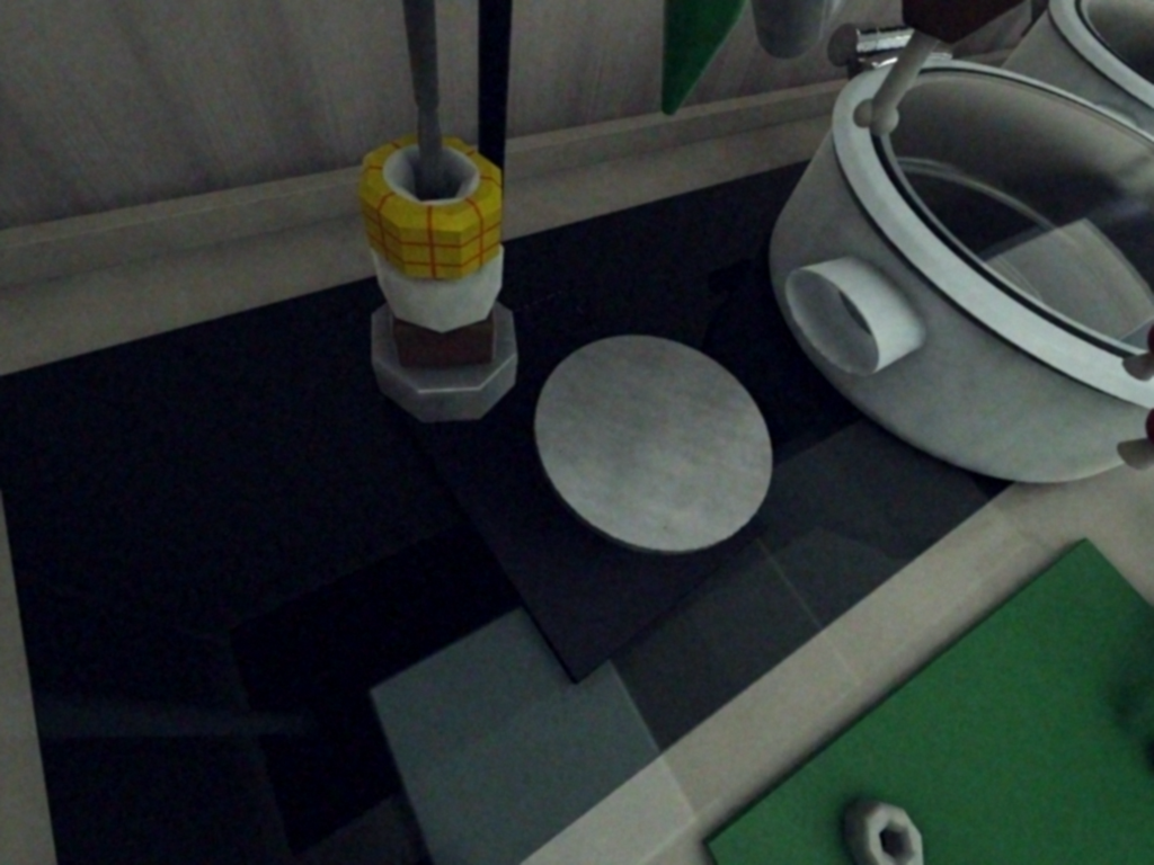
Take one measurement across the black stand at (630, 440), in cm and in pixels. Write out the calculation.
Real span ≈ 15.6 cm
Edge pixels: (479, 539), (732, 375)
Apparent span = sqrt((732 - 479)^2 + (539 - 375)^2) = 302 px
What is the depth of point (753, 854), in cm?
23.7
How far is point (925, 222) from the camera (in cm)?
29.6
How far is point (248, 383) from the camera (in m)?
0.313
